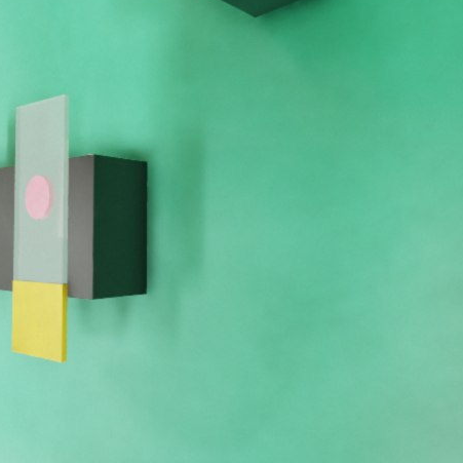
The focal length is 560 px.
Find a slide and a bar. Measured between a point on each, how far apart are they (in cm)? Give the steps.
Slide: pixel (41, 272), depth ≈ 16.5 cm
Bar: pixel (95, 205), depth ≈ 15.5 cm
Gap in the image plane ≈ 2.7 cm
Depth gap = 16.5 − 15.5 = 1.0 cm
Total distance = √(gap in the image plane² + depth gap²) = √(2.7² + 1.0²) = 2.9 cm
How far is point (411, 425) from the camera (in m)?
0.12
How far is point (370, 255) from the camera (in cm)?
12.6
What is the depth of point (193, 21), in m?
0.16
